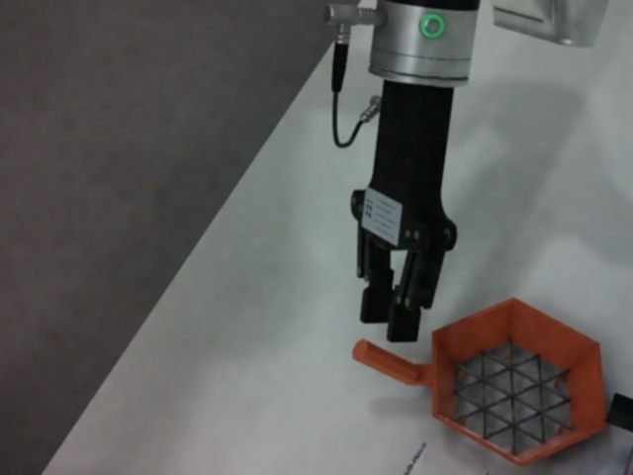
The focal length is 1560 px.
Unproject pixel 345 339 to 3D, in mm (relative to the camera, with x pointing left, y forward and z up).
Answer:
(-18, 967, -64)

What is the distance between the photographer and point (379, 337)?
97.0cm

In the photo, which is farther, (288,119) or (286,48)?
(286,48)

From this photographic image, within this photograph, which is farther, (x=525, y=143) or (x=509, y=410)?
(x=525, y=143)

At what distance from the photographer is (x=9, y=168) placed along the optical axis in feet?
6.459

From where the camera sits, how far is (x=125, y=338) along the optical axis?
1.829 meters

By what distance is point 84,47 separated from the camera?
210.1cm

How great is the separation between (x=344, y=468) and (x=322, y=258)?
152 millimetres

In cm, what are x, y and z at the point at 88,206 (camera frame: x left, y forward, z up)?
(28.4, 194.2, 3.9)

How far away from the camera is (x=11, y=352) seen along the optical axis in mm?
1808

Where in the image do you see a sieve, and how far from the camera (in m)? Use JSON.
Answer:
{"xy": [554, 332], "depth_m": 0.946}

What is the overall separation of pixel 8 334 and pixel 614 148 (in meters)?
0.954

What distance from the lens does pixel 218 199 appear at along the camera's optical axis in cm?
196.1

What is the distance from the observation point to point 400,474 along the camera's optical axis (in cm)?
91.4

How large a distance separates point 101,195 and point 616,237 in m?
1.038

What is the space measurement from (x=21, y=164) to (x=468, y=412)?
3.772 feet

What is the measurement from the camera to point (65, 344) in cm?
181.9

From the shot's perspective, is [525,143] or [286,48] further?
[286,48]
